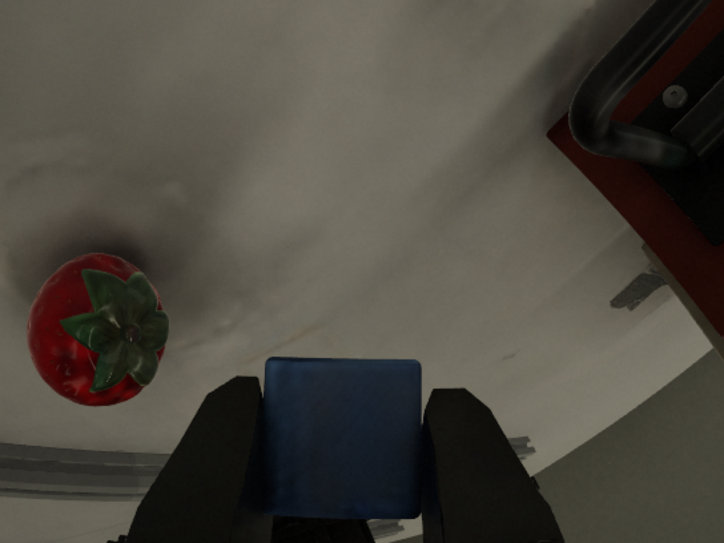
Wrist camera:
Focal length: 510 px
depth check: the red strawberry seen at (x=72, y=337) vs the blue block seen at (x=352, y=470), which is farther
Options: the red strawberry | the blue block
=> the red strawberry
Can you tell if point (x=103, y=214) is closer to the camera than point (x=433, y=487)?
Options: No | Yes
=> No
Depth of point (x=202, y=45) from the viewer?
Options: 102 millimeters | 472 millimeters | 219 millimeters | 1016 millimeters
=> 102 millimeters
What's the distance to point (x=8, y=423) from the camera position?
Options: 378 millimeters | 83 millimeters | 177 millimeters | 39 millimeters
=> 177 millimeters
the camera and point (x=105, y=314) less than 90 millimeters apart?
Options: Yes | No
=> No
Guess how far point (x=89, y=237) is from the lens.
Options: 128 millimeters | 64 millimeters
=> 128 millimeters
